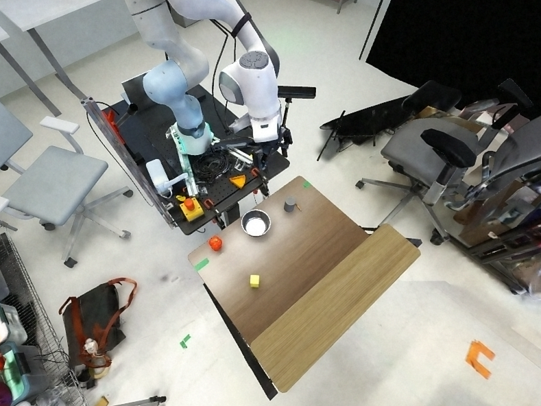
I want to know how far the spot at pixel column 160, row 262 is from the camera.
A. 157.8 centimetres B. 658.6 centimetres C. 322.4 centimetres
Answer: A
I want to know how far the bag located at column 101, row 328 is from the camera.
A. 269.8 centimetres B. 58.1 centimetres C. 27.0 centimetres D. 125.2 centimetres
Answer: D
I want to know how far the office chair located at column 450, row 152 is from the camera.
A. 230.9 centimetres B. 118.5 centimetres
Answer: B
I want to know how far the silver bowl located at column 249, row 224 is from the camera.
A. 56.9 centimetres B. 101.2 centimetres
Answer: B
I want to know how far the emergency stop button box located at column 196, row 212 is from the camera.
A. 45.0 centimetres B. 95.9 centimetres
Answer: B
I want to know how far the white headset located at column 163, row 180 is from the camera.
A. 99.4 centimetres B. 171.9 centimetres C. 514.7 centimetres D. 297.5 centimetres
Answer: A
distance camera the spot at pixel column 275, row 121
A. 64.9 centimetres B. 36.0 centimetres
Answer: A
